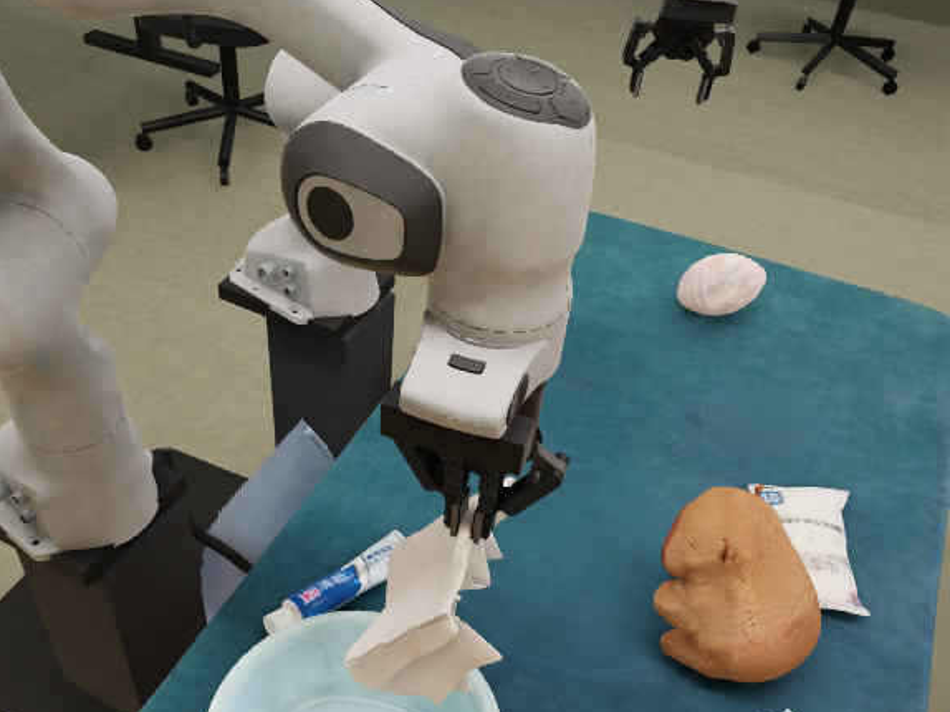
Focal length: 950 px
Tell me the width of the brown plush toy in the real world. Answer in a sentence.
I'd say 14.6 cm.
